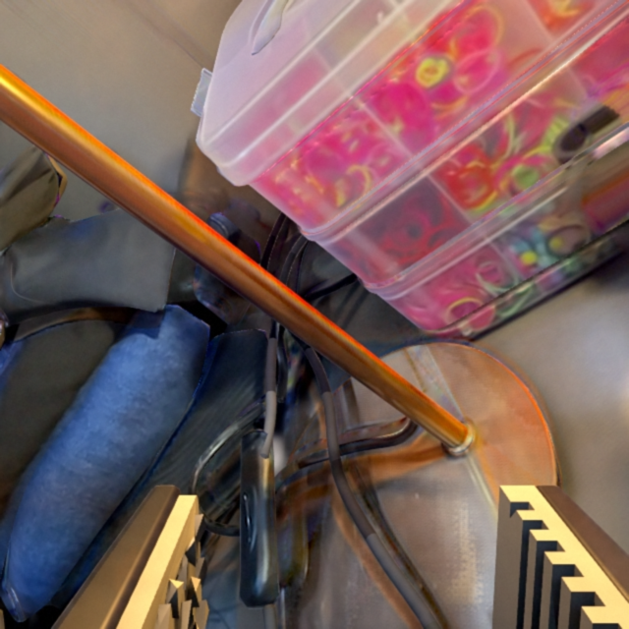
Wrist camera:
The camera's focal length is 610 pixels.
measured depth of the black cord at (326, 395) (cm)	28.1
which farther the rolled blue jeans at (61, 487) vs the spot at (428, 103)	rolled blue jeans at (61, 487)
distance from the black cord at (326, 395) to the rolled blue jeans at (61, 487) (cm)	13.4
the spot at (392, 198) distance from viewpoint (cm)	23.1
